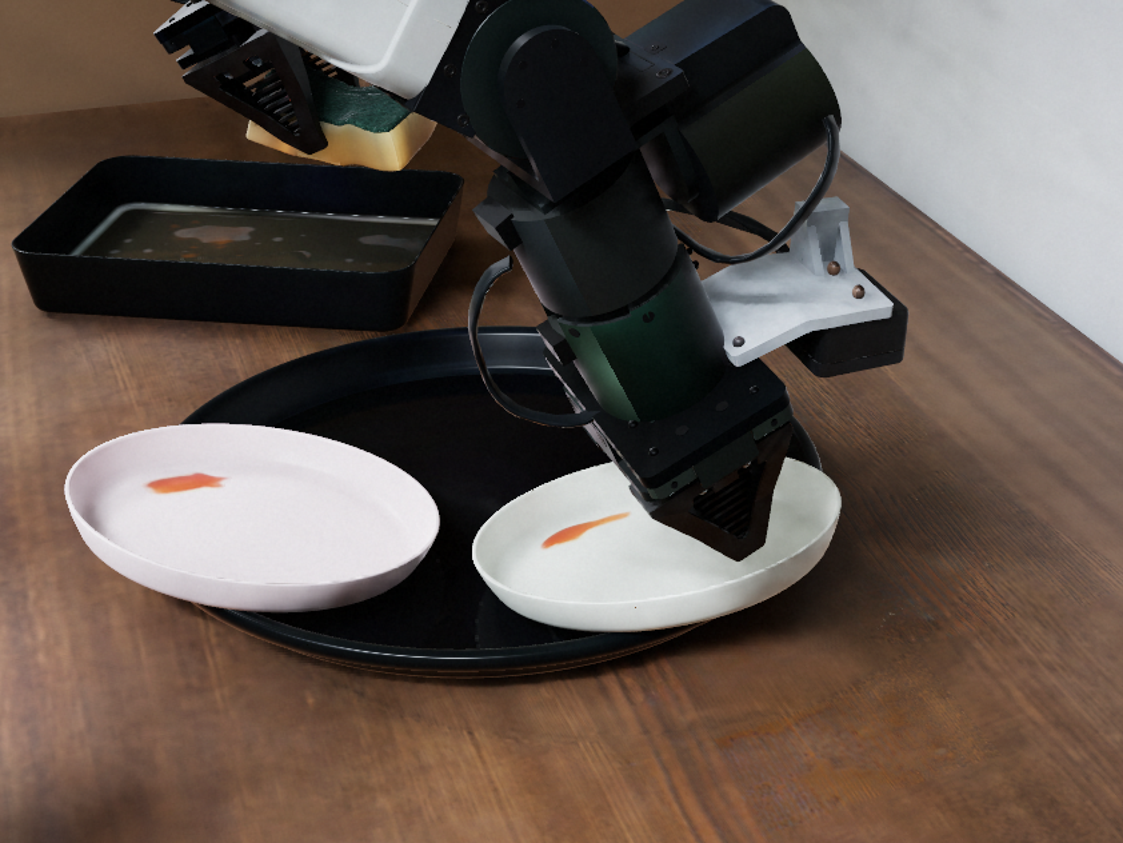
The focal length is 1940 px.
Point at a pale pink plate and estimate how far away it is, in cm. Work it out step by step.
Pixel: (164, 520)
Edge pixels: (66, 501), (437, 535)
Span in the image = √((437 - 66)² + (535 - 501)²) = 373 px
Real span ≈ 18.3 cm
Distance from the camera = focal length · real span / span in the image = 1940 · 18.3 / 373 = 95.2 cm
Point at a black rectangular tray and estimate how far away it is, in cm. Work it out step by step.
Pixel: (268, 244)
Edge pixels: (22, 231), (446, 253)
Span in the image = √((446 - 22)² + (253 - 231)²) = 425 px
Real span ≈ 27.8 cm
Distance from the camera = focal length · real span / span in the image = 1940 · 27.8 / 425 = 126.9 cm
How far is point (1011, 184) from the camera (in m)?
1.300
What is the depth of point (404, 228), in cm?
136.6
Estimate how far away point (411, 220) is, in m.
1.376
